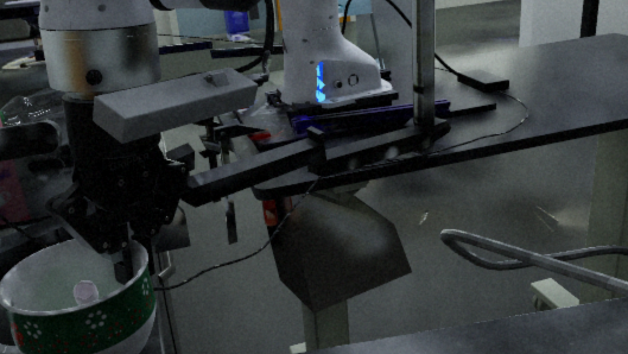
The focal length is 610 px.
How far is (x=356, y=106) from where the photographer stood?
1167 millimetres

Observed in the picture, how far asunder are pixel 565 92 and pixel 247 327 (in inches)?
50.37

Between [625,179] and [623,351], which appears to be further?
[625,179]

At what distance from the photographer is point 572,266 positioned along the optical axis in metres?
0.380

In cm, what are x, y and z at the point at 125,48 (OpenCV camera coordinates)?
(-14.2, -9.7, 45.6)

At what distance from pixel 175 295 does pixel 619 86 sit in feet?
5.393

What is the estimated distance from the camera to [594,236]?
1647mm

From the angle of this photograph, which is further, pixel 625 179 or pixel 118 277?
pixel 625 179

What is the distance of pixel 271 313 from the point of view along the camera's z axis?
211.5cm

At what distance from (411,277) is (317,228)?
1098mm

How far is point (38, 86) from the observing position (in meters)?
1.550

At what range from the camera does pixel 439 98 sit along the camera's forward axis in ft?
4.142

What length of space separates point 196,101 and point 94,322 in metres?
0.189

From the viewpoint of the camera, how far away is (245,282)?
2.307 meters

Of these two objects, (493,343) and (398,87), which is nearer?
(493,343)

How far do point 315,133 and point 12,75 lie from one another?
1.239 m

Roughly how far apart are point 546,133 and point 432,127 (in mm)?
225

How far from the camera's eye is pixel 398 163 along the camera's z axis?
994 mm

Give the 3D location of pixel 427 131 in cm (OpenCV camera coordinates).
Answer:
(18.3, -7.3, 97.5)

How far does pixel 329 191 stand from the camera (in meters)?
1.246

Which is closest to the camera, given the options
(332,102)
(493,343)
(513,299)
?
(493,343)

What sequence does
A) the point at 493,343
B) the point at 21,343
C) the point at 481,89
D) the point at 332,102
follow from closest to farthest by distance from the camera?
the point at 21,343, the point at 493,343, the point at 332,102, the point at 481,89

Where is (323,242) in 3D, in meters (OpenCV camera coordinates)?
(0.020, 0.137, 1.265)
